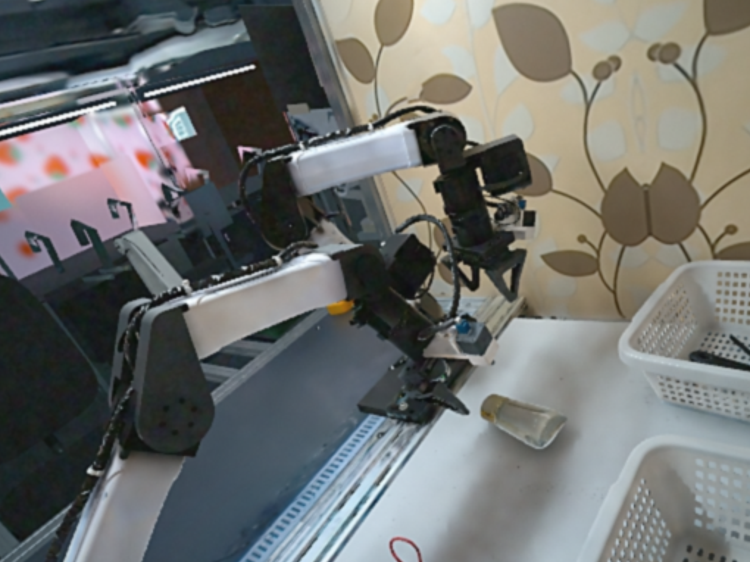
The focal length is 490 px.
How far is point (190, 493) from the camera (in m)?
0.815
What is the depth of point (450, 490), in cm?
65.1
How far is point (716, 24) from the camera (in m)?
0.633
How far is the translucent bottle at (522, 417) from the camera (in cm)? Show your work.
Real span ≈ 8.9 cm
Endpoints: (498, 405), (555, 434)
Span in the image = √((555 - 498)² + (434 - 405)²) = 64 px
Distance from the camera = focal length × real span / span in the image = 490 × 8.9 / 64 = 68.1 cm
